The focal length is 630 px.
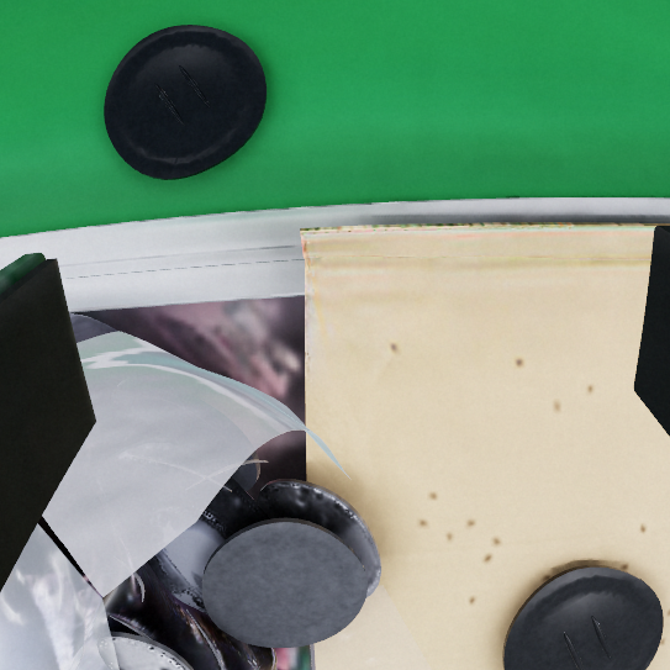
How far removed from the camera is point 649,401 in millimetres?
89

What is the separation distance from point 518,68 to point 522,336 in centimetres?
14.1

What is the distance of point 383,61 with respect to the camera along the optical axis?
0.957 feet

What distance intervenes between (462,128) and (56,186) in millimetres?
205

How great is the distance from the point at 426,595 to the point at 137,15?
32.4 cm

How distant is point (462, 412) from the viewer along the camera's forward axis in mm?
259

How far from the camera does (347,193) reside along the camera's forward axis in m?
0.291

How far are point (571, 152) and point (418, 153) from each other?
0.078 metres

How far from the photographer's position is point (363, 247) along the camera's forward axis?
24.7 cm

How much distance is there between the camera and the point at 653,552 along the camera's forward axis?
26.4 centimetres

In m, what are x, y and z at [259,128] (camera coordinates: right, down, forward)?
(-0.037, -0.099, 0.292)

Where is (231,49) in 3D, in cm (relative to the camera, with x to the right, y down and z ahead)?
(-5.2, -14.1, 28.7)

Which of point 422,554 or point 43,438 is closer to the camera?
point 43,438

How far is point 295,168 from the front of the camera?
29.1cm

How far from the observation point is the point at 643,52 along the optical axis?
0.289 meters

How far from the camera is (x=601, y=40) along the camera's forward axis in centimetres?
29.0

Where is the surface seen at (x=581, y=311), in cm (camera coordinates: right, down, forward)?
(10.5, -1.0, 25.4)

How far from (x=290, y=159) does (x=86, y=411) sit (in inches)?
8.64

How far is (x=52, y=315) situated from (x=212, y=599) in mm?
182
